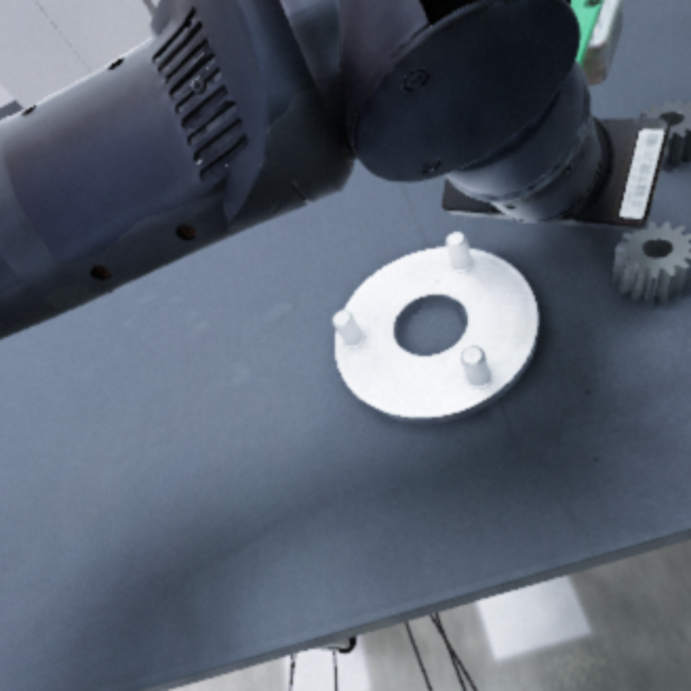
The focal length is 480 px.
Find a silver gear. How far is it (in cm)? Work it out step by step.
Position in the image: (675, 253)
Opposite edges: (644, 298), (666, 221)
Size in pixels = sqrt((666 - 644)^2 + (298 - 221)^2) = 80 px
Real size ≈ 4.6 cm
Depth = focal length * real size / size in pixels = 480 * 4.6 / 80 = 27.6 cm
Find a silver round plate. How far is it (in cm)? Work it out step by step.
Position in the image: (435, 390)
Opposite edges: (345, 381), (530, 288)
Size in pixels = sqrt((530 - 345)^2 + (381 - 288)^2) = 207 px
Real size ≈ 13.5 cm
Depth = focal length * real size / size in pixels = 480 * 13.5 / 207 = 31.3 cm
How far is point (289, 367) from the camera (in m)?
0.355
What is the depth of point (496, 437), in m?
0.276
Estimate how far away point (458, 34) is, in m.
0.098
